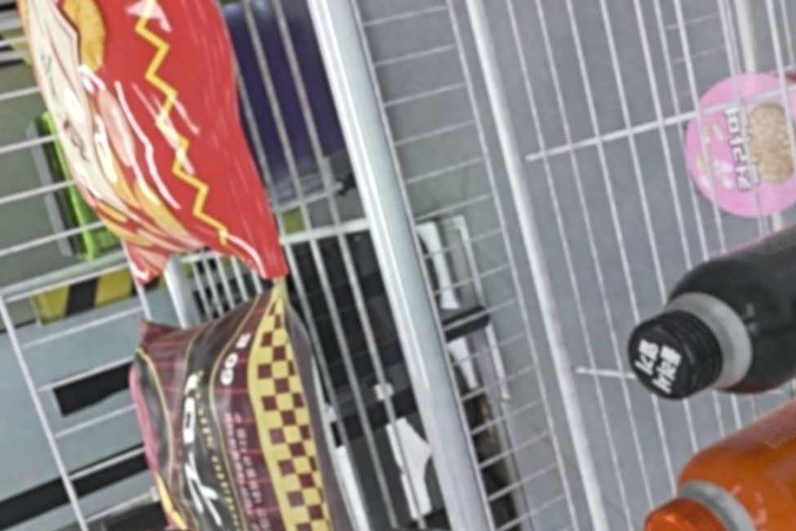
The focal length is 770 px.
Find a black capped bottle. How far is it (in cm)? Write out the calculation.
Location: (758, 329)
Edge pixels: (712, 258), (768, 391)
Size in the image = √((768 - 712)² + (391 - 258)²) = 144 px
True size ≈ 6.3 cm
Distance from the camera = focal length · true size / size in the image = 770 · 6.3 / 144 = 33.7 cm
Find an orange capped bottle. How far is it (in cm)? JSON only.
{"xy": [743, 517], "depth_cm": 35.5}
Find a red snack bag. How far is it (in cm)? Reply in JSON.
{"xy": [164, 38], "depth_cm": 22.8}
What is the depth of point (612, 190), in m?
1.226
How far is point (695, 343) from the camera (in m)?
0.318
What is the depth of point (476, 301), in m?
1.632
